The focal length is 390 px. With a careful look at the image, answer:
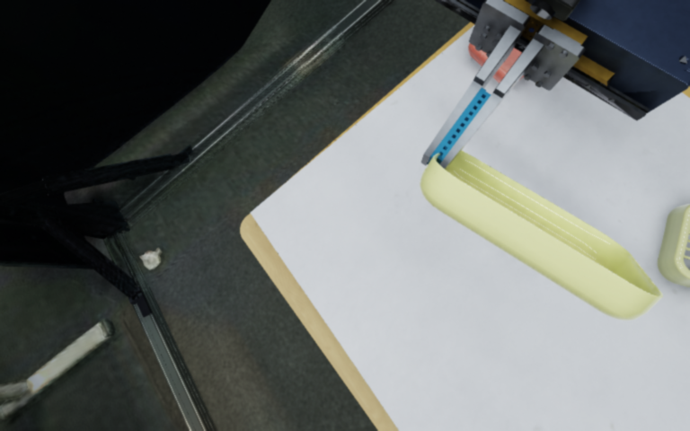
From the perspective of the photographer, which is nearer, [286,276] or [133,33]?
[286,276]

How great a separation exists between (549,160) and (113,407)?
4.752 ft

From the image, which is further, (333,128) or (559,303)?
(333,128)

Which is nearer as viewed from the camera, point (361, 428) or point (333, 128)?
point (361, 428)

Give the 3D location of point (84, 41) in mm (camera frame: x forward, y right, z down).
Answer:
(1154, -765, -511)

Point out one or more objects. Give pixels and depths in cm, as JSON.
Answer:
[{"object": "drip tray", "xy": [579, 267], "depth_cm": 17.2}, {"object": "light green soap dish", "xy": [679, 237], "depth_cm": 39.8}]

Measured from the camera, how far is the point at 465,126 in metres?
0.213

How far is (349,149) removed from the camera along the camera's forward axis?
54.7cm

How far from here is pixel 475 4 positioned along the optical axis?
238mm

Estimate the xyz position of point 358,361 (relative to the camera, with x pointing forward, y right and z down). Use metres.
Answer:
(0.481, 0.016, 0.179)

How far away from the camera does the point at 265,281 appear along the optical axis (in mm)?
1234

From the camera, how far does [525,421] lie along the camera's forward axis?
16.68 inches

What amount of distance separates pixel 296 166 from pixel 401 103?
0.790 m

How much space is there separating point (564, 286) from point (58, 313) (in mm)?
1696

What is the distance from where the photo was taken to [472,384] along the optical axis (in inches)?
17.50

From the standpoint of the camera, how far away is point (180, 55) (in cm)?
133.7

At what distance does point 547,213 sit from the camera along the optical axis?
247mm

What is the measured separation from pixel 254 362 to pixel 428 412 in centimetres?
85.1
